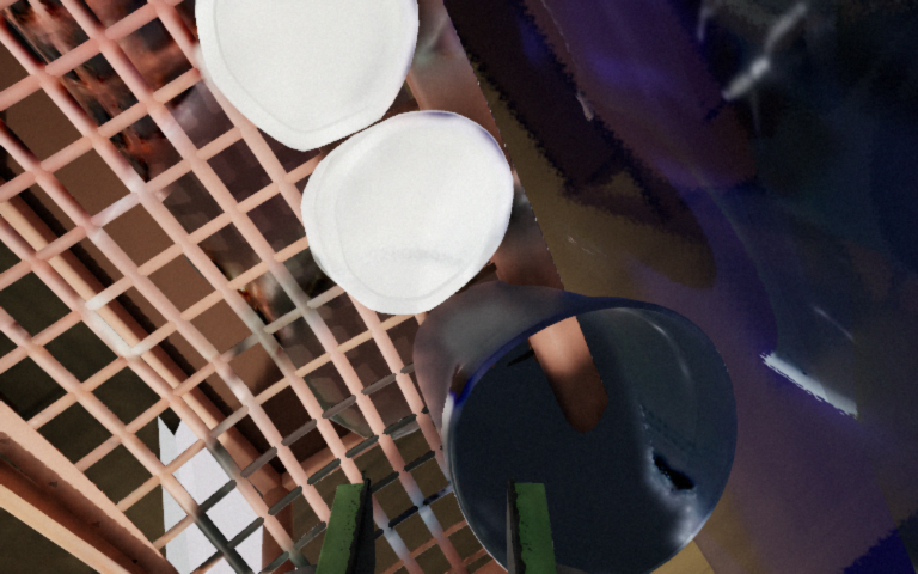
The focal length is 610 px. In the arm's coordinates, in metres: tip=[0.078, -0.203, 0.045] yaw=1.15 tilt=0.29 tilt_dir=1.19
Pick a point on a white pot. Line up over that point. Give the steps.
White pot: pixel (390, 238)
Going straight down, the gripper lands at: (375, 351)
Offset right in the image ≈ -0.002 m
Offset up in the image ≈ 0.059 m
Image right, in the arm's axes = (cos(yaw), sin(yaw)) = (cos(1.15), sin(1.15)) = (0.408, 0.913)
Image up, in the arm's axes = (-sin(yaw), cos(yaw)) = (-0.913, 0.408)
Move = offset right × image right + offset up × image up = -0.002 × (0.408, 0.913) + 0.059 × (-0.913, 0.408) = (-0.055, 0.022) m
Target = tip + move = (0.078, -0.203) + (-0.055, 0.022) = (0.023, -0.181) m
Distance to move = √((-0.055)² + 0.022²) = 0.059 m
Lined up before moving (within 0.02 m)? 0.059 ≥ 0.02, so no
